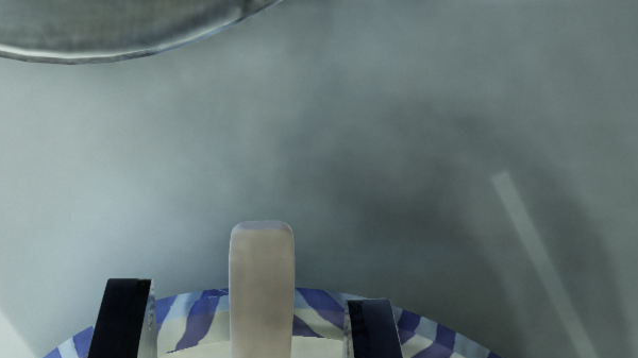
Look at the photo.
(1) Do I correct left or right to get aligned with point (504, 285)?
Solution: right
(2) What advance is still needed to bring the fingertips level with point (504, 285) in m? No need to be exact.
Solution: 0.05
